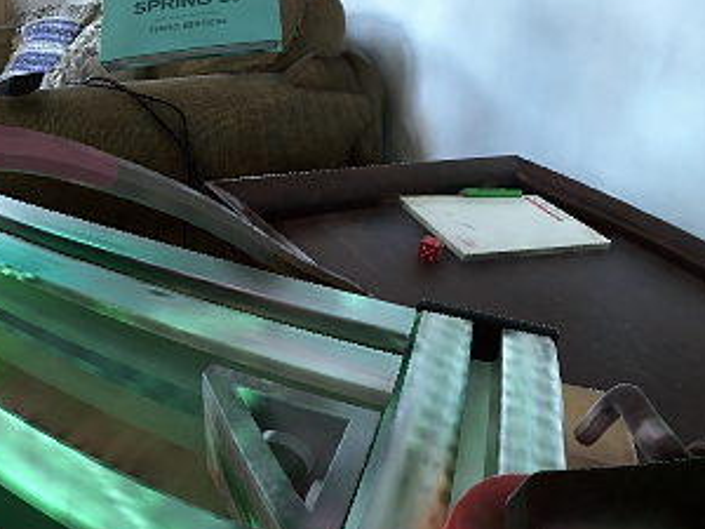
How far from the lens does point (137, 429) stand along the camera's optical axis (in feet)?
0.41

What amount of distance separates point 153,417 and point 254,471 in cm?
5.0

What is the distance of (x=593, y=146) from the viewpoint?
0.60 metres

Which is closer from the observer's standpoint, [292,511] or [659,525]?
[659,525]

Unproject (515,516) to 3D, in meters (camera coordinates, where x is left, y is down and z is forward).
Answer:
(-0.022, 0.034, 0.062)

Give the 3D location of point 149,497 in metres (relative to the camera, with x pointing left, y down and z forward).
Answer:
(0.030, 0.036, 0.069)

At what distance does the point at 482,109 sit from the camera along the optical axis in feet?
2.39

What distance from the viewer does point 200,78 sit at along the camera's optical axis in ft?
2.19

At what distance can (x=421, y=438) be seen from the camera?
90 millimetres

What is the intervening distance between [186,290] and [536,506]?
3.64 inches

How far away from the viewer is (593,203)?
0.55m

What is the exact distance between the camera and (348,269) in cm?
37.4

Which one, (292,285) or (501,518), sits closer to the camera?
(501,518)

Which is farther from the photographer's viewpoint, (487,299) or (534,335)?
(487,299)

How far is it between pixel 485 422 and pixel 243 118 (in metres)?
0.60

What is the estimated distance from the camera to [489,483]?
0.233 feet
